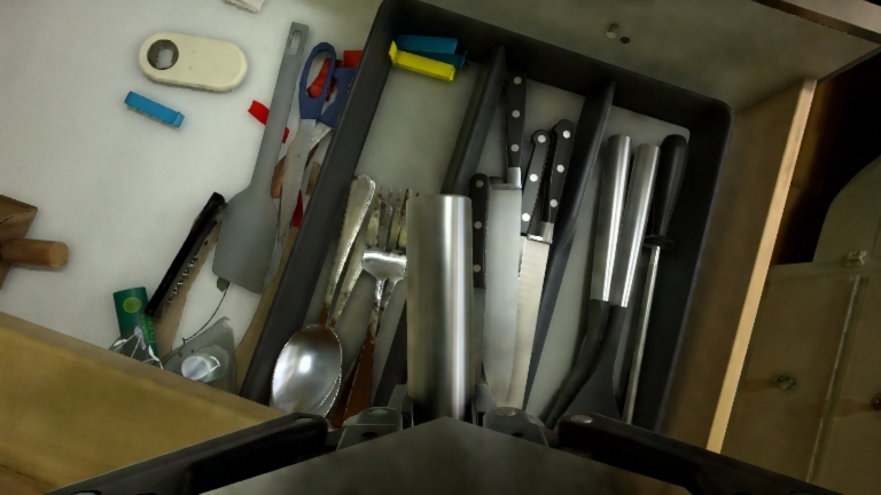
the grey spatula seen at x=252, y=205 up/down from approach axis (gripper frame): up 11.6 cm
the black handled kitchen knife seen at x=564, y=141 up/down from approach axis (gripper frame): up 17.4 cm
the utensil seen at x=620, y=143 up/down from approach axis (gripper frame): up 17.2 cm
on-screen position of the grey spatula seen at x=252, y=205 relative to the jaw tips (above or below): above
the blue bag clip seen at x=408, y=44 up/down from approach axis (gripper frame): up 27.0 cm
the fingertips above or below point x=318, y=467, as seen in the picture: above
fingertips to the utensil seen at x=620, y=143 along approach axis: 26.0 cm
